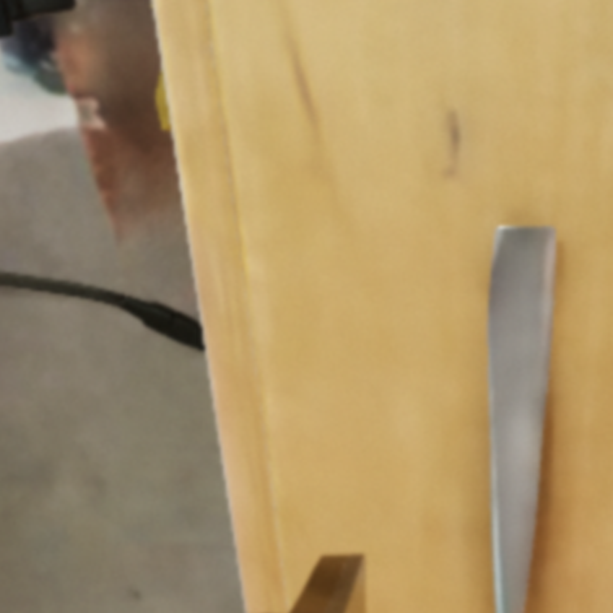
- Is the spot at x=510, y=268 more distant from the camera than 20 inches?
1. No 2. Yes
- 1.
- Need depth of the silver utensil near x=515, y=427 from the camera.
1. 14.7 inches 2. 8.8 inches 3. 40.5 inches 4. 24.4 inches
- 2.
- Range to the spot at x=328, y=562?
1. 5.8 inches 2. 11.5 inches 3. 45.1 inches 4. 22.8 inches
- 1.
